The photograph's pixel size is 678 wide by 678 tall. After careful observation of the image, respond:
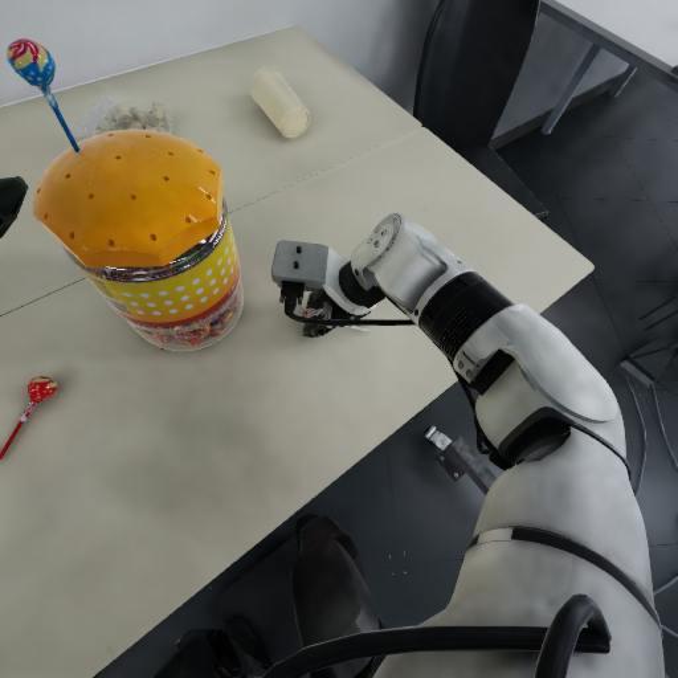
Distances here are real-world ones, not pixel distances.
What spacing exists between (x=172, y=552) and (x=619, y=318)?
5.937ft

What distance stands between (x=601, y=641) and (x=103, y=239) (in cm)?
34.4

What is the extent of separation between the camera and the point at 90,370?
439mm

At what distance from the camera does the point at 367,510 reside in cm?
113.3

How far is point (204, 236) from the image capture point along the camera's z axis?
31.8 centimetres

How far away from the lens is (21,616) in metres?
0.332

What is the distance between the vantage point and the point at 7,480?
38.0cm

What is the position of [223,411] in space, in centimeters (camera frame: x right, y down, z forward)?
(-13.4, 8.4, 43.1)

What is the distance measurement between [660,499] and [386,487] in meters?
0.916

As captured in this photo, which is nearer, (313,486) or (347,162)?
(313,486)

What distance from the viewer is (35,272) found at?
49.1 cm

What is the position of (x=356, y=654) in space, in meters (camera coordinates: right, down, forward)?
(0.005, 0.085, 0.101)

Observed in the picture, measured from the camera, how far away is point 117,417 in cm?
41.7

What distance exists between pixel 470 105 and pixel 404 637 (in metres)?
1.405

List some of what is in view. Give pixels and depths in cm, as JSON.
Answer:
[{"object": "off-white cup", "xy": [278, 92], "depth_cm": 62.2}, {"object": "jar", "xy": [212, 307], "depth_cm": 39.3}, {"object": "red lollipop", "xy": [47, 386], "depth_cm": 40.3}, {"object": "blue lollipop", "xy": [32, 57], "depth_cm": 23.2}]

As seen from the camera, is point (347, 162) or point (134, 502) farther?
point (347, 162)

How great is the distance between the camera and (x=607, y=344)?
1489 mm

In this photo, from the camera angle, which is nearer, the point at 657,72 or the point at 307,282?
the point at 307,282
